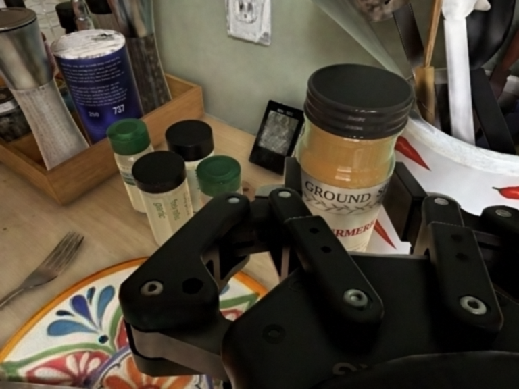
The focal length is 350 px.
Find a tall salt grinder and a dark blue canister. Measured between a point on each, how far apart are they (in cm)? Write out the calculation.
Tall salt grinder: at (43, 118), depth ≈ 39.6 cm
Dark blue canister: at (100, 84), depth ≈ 42.4 cm
Difference across the image ≈ 7.0 cm
Depth difference = 42.4 − 39.6 = 2.8 cm
Straight-line distance = √(difference across the image² + depth difference²) = √(7.0² + 2.8²) = 7.5 cm
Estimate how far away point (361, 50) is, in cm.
38.0
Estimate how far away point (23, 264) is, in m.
0.374
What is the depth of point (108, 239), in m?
0.399
